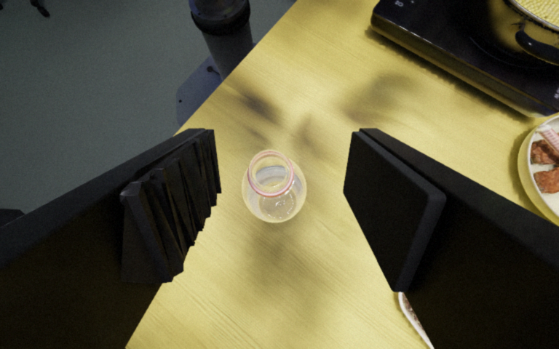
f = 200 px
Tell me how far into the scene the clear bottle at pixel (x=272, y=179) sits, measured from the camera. ~0.297 m
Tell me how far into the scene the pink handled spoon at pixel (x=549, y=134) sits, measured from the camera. ~0.318 m
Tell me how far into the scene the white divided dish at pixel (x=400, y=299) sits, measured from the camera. ~0.290 m
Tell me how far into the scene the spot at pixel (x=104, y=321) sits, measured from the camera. ~0.034 m
